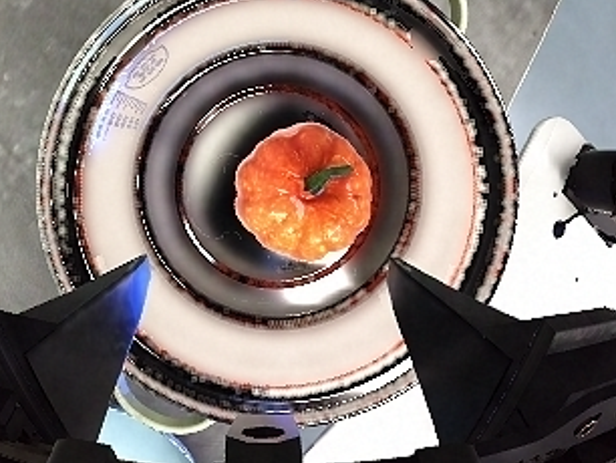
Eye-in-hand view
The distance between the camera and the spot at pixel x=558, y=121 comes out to 11.8 in.
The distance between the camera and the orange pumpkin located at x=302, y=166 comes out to 7.3 in.
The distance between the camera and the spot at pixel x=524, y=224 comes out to 12.4 in.
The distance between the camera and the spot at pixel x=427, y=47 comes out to 6.2 in.
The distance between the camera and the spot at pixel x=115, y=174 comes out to 7.8 in.
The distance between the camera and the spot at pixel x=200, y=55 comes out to 8.0 in.
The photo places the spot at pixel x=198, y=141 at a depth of 9.2 in.
